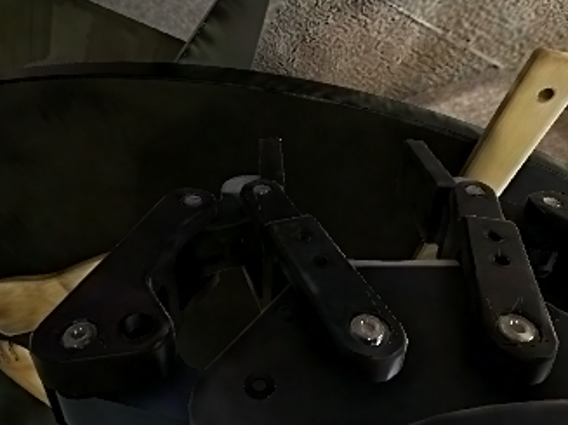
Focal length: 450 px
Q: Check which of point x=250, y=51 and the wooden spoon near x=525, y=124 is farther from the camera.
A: point x=250, y=51
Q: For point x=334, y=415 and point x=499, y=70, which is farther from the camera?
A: point x=499, y=70
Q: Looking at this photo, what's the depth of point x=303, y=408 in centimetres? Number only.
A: 7.1
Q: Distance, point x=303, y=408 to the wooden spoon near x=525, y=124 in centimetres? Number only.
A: 18.8
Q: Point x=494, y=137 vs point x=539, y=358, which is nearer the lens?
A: point x=539, y=358
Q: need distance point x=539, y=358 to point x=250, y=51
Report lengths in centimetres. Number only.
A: 38.5
